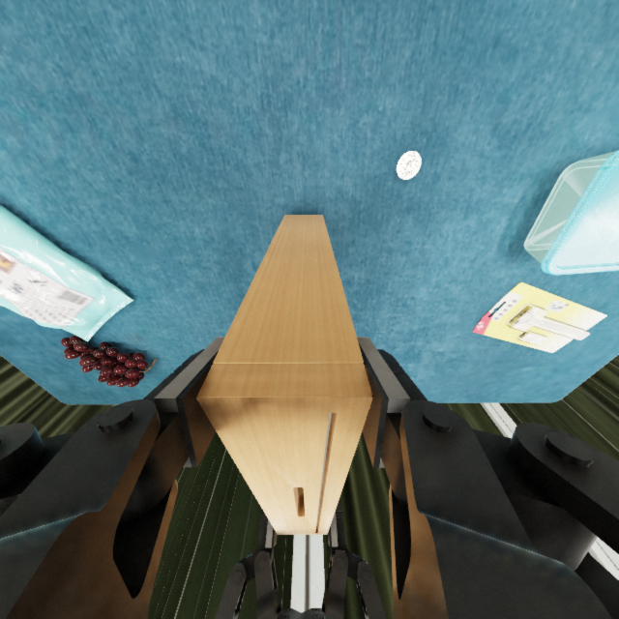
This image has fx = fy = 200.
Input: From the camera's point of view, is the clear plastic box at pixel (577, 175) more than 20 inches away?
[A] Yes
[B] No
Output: B
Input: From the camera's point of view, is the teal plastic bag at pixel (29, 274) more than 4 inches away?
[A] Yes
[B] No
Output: A
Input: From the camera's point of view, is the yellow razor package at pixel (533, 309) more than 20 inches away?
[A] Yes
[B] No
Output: B
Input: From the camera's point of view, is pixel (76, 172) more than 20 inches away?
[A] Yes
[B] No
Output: B
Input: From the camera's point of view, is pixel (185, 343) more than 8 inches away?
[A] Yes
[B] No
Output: A
